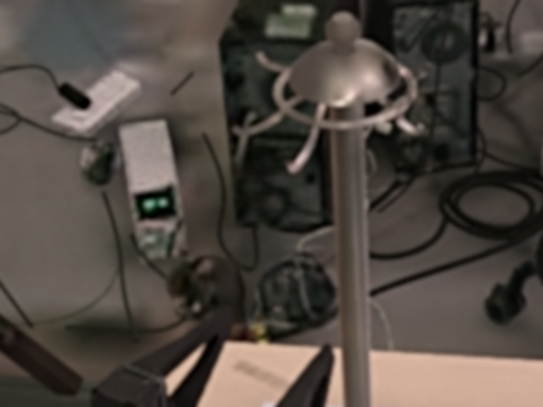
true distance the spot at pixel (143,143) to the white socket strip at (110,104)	0.37 meters.
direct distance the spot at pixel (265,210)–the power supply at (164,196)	0.19 meters.
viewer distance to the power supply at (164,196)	2.27 meters.
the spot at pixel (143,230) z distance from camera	2.31 meters.
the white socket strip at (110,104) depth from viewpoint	2.71 meters.
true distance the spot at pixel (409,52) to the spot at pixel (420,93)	0.09 meters.
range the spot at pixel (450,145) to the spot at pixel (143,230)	0.57 meters.
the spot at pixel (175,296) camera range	2.20 meters.
